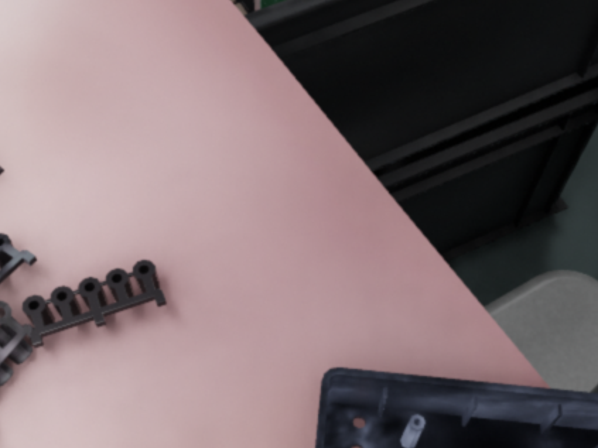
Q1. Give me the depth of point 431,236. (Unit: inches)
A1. 42.0

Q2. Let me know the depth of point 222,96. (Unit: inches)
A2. 13.2

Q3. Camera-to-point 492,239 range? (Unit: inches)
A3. 45.1

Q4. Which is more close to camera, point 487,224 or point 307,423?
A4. point 307,423

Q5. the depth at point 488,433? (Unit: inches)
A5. 9.9

